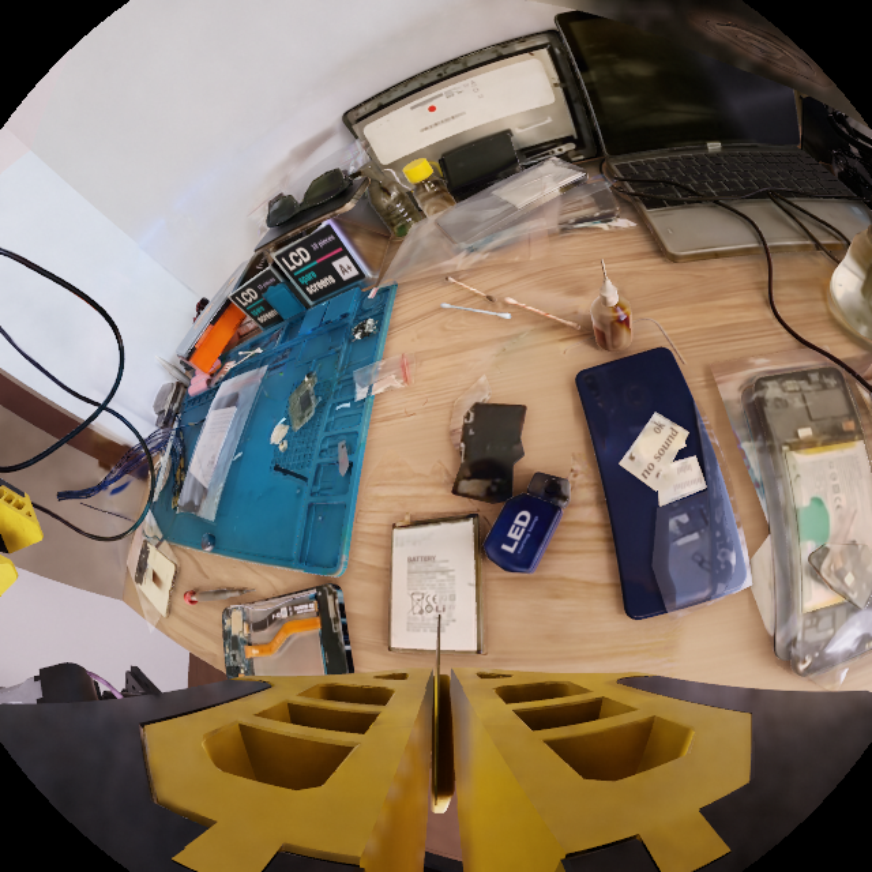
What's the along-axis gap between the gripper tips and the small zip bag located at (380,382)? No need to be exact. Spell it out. nine inches
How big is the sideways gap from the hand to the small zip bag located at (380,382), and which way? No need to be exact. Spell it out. left two inches
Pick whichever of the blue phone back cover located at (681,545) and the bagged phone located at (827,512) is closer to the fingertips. the blue phone back cover
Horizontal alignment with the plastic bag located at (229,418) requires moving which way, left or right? left
